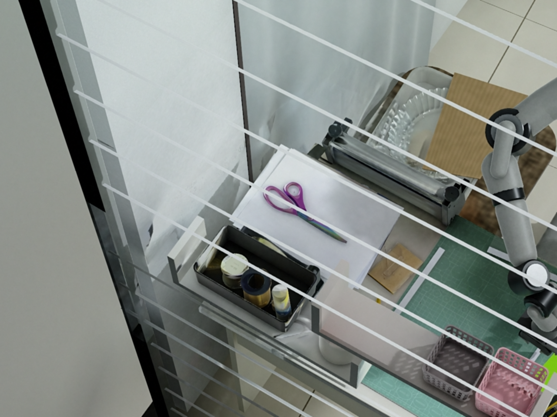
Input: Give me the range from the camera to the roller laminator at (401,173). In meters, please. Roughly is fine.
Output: 2.7 meters
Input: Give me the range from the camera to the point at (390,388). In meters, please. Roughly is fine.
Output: 2.6 meters
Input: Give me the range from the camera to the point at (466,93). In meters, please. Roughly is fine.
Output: 3.5 meters
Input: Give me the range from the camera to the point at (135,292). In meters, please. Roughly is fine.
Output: 2.6 meters
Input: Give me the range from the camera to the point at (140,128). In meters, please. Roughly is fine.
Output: 2.2 meters
